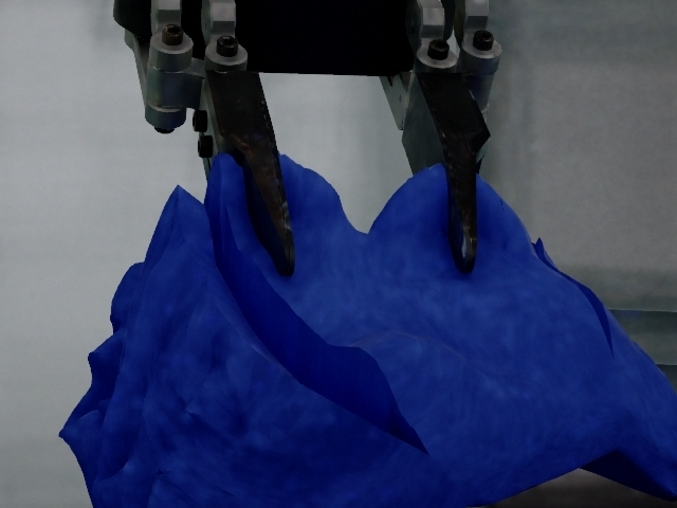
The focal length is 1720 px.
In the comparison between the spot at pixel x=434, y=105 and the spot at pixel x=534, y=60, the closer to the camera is the spot at pixel x=434, y=105.
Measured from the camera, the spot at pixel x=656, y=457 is 15.1 inches away.
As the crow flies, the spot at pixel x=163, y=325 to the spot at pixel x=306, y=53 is 4.0 inches.
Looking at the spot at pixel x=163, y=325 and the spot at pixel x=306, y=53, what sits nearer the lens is the spot at pixel x=163, y=325.
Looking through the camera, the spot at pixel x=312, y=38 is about 17.2 inches away.
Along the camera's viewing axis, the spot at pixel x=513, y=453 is 13.5 inches out.
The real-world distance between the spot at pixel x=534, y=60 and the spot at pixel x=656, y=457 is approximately 20.9 inches.
